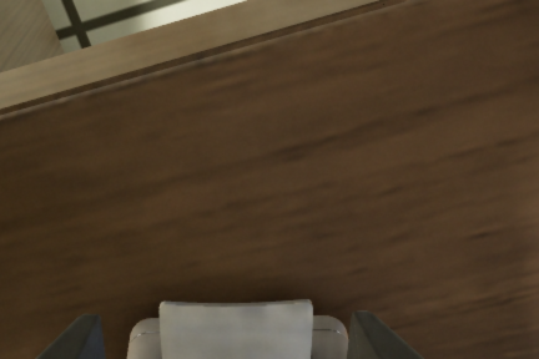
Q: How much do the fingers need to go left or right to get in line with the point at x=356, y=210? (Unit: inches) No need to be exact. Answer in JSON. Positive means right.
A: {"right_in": 1}
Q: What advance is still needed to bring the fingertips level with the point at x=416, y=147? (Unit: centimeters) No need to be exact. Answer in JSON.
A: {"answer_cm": 3}
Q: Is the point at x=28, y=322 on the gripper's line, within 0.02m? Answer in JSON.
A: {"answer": false}
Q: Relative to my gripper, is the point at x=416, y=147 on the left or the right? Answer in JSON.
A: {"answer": "right"}
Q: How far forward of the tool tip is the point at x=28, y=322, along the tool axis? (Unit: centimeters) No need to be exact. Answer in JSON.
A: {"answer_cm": 3}
